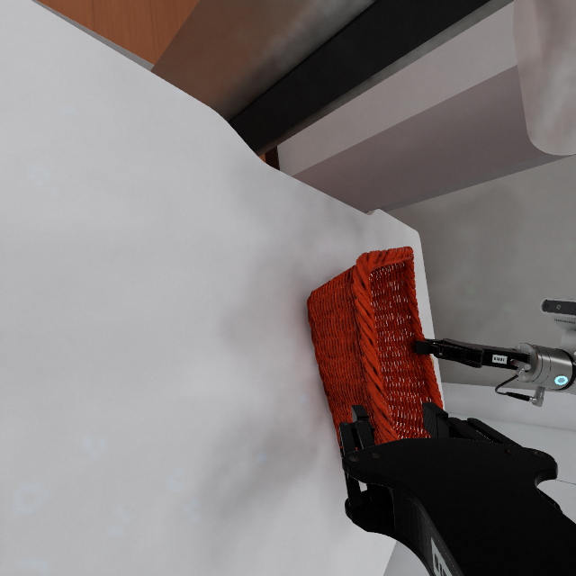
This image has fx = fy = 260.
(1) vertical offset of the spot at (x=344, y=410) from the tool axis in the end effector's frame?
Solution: down: 3.9 centimeters
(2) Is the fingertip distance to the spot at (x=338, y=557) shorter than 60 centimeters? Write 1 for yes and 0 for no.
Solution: 1
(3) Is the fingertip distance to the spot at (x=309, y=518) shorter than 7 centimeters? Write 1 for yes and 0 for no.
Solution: 0
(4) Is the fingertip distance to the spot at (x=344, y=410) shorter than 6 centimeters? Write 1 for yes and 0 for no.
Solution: 0
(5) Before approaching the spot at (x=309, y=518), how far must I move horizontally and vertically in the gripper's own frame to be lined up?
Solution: left: 5.8 centimeters and down: 13.8 centimeters
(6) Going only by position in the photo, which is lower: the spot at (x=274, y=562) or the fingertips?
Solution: the spot at (x=274, y=562)
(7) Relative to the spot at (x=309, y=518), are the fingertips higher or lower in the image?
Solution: higher
